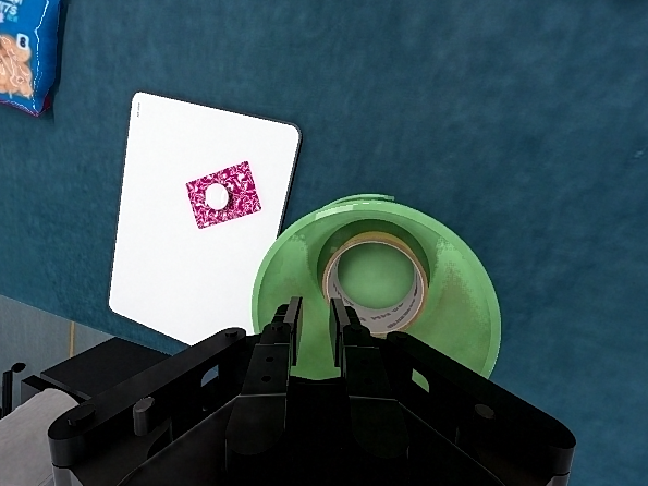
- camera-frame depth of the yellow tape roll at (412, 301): 23 cm
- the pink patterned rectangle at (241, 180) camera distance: 27 cm
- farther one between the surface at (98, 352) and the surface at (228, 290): The surface at (98, 352)
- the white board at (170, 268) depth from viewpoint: 31 cm
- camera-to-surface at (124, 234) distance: 32 cm
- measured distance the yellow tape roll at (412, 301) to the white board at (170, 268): 29 cm
